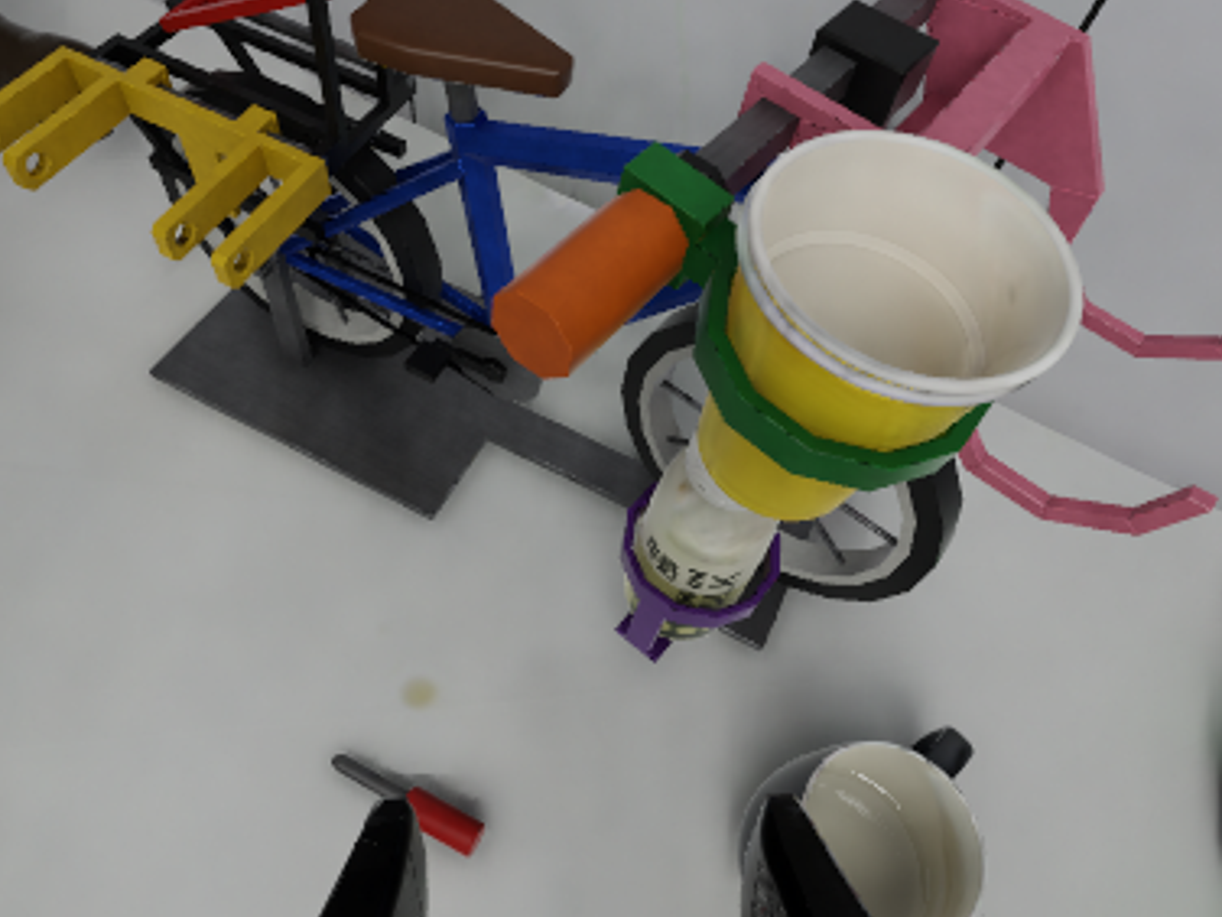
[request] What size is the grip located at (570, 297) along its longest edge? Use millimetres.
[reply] 53 millimetres.
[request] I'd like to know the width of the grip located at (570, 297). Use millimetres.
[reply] It measures about 24 millimetres.
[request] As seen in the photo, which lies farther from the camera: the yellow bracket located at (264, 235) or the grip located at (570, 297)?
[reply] It would be the yellow bracket.
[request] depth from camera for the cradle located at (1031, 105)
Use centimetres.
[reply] Close to 29.4 centimetres.
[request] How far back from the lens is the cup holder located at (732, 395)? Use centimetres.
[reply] I'd say 20.4 centimetres.
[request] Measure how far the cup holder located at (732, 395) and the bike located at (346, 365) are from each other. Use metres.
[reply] Around 0.397 metres.
